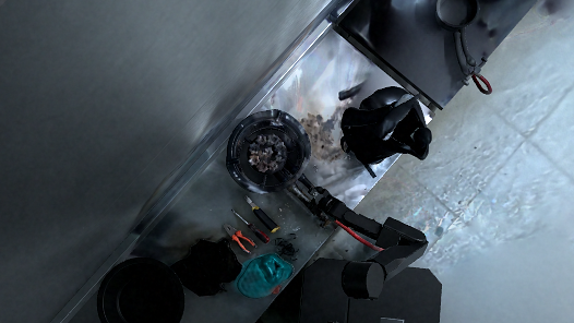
Length of the straight line joining the round black container seen at (138, 292) and the orange handled pliers seen at (234, 235)?
a. 0.5 m
b. 0.2 m
a
What distance is there between the black bag seen at (377, 121) and the black rag seen at (219, 262)?
a. 0.9 m
b. 2.4 m
c. 1.5 m
a
Which is further off, the black bag seen at (377, 121) or pixel (225, 2)?
a. pixel (225, 2)
b. the black bag seen at (377, 121)
b
